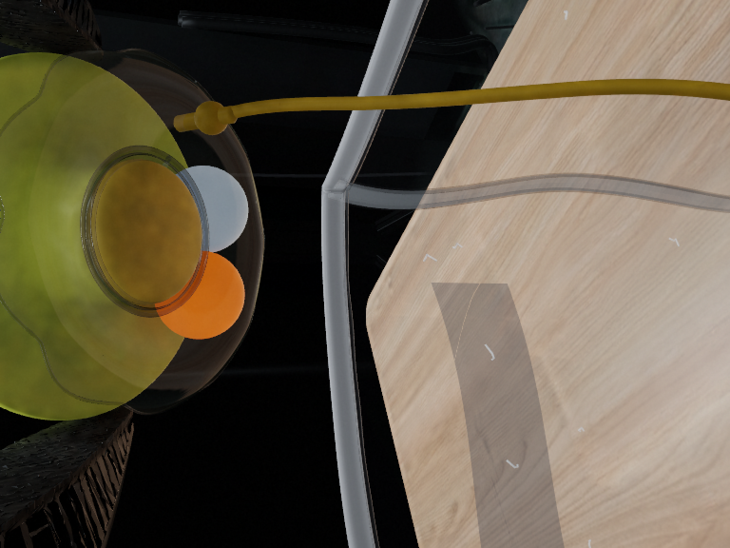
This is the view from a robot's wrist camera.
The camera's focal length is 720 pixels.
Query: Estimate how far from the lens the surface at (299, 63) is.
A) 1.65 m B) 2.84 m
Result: A) 1.65 m
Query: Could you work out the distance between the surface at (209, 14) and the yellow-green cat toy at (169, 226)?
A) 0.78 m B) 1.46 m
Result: B) 1.46 m
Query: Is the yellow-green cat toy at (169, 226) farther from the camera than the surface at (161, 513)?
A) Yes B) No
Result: B) No
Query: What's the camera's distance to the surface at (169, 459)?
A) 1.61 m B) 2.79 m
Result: A) 1.61 m
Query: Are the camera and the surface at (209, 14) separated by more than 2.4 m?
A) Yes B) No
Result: B) No
